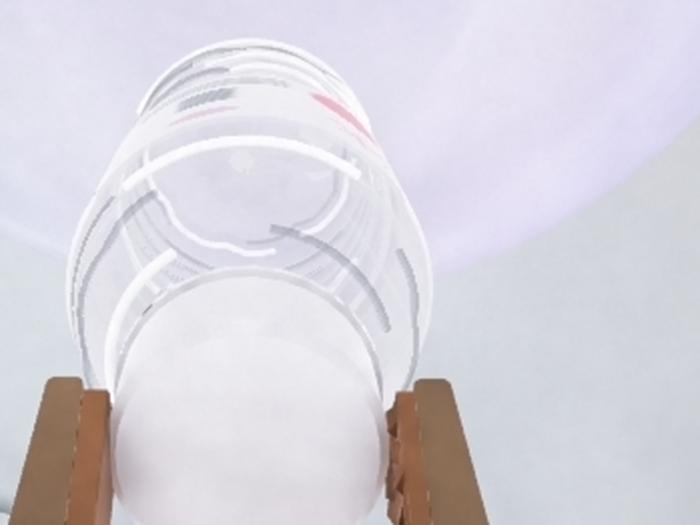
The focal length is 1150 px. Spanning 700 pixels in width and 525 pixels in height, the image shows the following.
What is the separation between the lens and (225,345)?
12.7cm

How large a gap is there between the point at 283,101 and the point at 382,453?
0.260 feet

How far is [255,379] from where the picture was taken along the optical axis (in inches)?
5.05

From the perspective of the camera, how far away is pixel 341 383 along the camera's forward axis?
0.129 m

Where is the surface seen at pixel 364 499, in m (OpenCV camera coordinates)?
(0.002, 0.028, 0.134)

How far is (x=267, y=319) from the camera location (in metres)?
0.128

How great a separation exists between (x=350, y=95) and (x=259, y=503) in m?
0.150

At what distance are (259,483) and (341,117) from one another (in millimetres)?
88

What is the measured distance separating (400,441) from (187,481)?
0.025 meters

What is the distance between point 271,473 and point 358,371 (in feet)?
0.052

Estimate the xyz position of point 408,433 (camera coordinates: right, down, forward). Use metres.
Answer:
(0.006, 0.019, 0.128)

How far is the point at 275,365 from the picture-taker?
0.128 m

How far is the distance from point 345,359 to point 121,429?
0.088ft

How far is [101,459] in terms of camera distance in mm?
122

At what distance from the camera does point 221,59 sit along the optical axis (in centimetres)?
25.1

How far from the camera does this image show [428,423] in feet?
0.422

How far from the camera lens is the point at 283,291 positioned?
139mm

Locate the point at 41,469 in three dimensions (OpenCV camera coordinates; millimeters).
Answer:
(-33, 22, 120)
